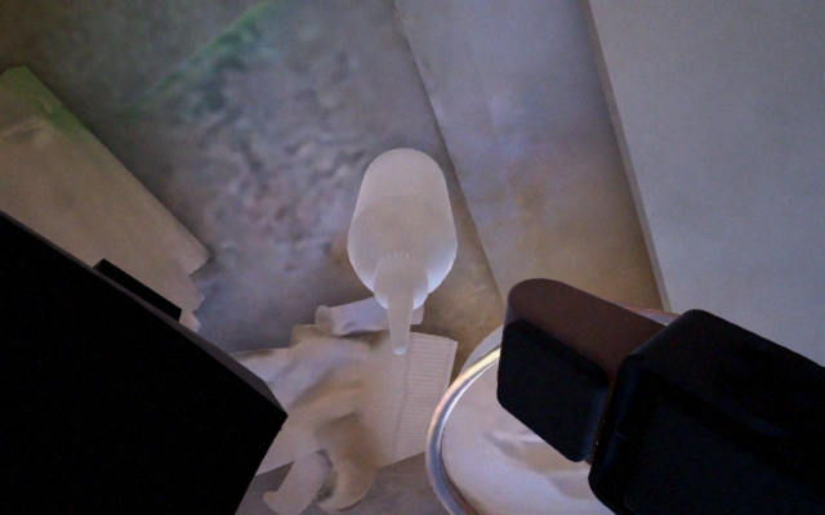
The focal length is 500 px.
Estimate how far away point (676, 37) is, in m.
0.181
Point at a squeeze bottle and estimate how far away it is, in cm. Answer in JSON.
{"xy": [414, 222], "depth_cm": 15.3}
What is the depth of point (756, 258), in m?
0.221
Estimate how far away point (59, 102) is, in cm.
20.6
